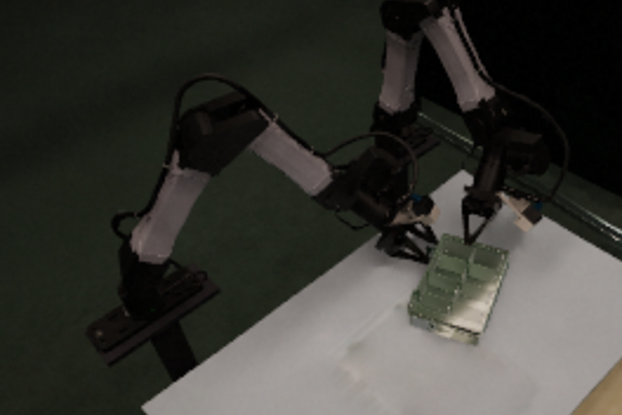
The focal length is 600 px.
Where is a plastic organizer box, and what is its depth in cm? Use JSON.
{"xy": [460, 288], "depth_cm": 105.4}
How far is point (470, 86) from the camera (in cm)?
105.4
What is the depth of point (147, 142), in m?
2.515
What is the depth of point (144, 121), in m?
2.628
